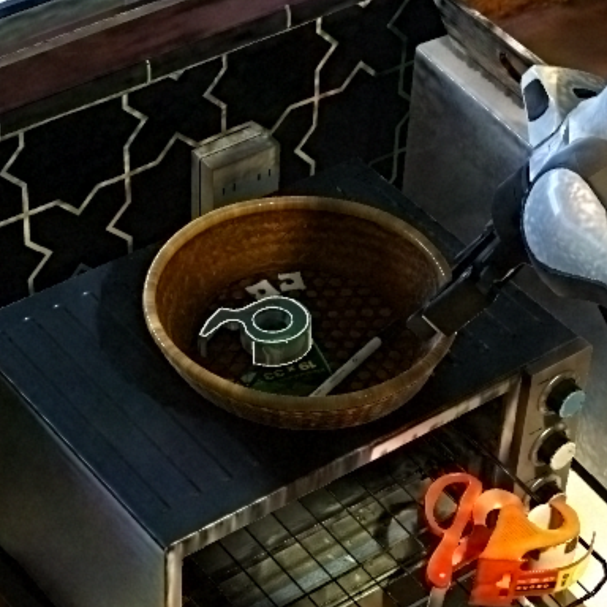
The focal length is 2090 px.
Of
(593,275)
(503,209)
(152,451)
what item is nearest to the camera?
(593,275)

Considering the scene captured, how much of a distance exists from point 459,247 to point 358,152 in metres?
0.33

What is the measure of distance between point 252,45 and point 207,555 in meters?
0.48

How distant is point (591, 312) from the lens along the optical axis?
6.023 ft

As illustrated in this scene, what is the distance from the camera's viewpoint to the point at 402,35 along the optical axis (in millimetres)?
2045

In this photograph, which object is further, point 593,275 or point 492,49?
point 492,49

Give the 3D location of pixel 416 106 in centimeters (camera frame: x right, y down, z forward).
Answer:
(10.6, -18.5, 197.7)

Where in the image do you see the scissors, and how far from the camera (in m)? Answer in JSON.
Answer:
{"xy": [456, 560], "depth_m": 1.671}

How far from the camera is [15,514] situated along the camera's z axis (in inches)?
69.29

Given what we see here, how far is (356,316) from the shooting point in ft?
5.63

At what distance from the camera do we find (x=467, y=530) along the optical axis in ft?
5.91

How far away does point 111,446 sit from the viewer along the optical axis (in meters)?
1.60

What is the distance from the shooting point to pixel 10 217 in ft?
6.11

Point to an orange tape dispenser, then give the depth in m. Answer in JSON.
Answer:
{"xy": [517, 538], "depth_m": 1.628}

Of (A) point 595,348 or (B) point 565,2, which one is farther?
(B) point 565,2

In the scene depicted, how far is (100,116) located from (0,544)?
389 mm

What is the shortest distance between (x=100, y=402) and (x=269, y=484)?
158 millimetres

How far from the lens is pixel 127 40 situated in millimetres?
1878

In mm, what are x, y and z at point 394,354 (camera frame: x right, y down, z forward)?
(73, 41, 1685)
